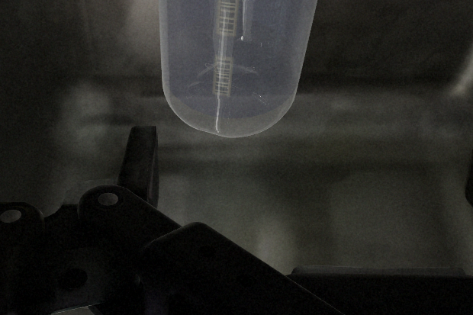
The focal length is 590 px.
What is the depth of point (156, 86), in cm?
36.9
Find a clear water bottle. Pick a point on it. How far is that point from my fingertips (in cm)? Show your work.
Where the fingertips would meet: pixel (304, 135), depth: about 17.4 cm
Clear water bottle: pixel (246, 11), depth: about 23.0 cm
Forward = object depth - fingertip depth = 23.0 - 17.4 = 5.6 cm
Right of the fingertips: about -1.1 cm
Down from the fingertips: about -4.7 cm
Straight-line distance = sqrt(forward^2 + right^2 + down^2) = sqrt(5.6^2 + (-1.1)^2 + (-4.7)^2) = 7.4 cm
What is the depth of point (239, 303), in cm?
8.3
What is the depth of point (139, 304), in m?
0.121
